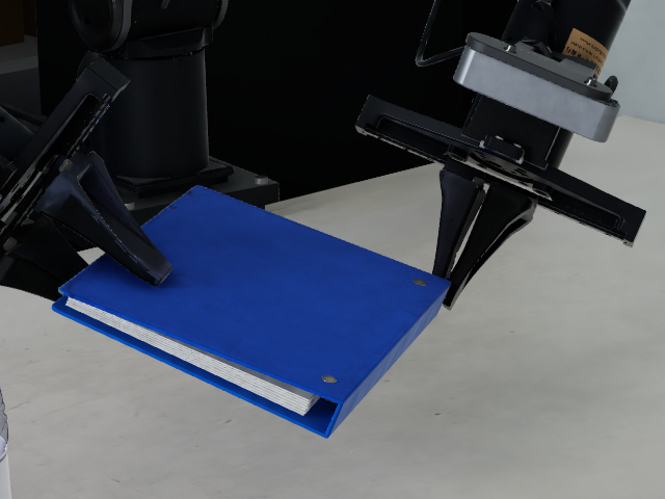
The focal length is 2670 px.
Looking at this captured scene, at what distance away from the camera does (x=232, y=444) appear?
140.9 centimetres

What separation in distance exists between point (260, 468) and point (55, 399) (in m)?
0.162

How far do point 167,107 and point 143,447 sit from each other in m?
0.428

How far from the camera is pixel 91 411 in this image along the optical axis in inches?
57.62

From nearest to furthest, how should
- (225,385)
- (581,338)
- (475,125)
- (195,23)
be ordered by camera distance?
(225,385) → (475,125) → (581,338) → (195,23)

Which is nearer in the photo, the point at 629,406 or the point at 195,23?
the point at 629,406

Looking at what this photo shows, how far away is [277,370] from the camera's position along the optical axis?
127.1 centimetres

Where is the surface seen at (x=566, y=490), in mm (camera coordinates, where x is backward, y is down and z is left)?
(-1337, 121, -118)

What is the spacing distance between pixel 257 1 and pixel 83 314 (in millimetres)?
1085

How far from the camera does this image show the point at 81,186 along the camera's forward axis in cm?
133.7

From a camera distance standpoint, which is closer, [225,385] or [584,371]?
[225,385]

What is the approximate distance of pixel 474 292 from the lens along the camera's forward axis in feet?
5.444

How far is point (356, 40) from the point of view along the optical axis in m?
2.262

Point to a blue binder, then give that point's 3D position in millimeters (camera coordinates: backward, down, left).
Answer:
(274, 308), at (-1336, 29, 29)

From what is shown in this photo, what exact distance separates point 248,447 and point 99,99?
219 millimetres

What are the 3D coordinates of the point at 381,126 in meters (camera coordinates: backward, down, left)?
(-1.458, -0.067, -0.027)

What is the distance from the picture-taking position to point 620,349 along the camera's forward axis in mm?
1547

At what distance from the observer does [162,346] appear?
1.289 m
